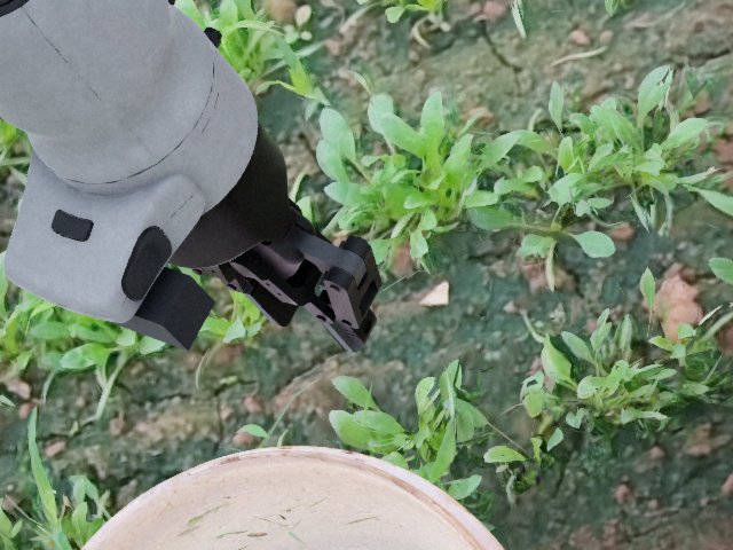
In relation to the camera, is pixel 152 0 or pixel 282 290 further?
pixel 282 290

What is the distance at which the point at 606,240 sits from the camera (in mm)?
1769

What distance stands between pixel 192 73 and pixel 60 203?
85mm

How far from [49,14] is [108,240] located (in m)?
0.129

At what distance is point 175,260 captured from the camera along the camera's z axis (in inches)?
50.31

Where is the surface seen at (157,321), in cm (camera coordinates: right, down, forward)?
(-8.9, 2.0, 121.8)

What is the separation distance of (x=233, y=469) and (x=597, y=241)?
405 mm

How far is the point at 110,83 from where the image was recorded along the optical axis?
115.2 centimetres

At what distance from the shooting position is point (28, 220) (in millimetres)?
1234

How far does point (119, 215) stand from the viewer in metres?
1.209

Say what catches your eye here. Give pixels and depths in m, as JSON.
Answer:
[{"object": "small green weed", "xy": [596, 241], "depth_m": 1.769}]

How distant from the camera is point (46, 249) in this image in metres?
1.225

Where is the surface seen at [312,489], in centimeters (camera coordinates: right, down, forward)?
(-2.8, 11.2, 149.0)

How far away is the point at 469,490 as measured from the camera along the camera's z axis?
5.653ft

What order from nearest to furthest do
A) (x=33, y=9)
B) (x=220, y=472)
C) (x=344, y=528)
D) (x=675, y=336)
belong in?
(x=33, y=9), (x=220, y=472), (x=344, y=528), (x=675, y=336)

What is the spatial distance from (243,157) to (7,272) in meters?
0.114

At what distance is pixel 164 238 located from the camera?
121.7 cm

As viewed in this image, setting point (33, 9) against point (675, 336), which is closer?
point (33, 9)
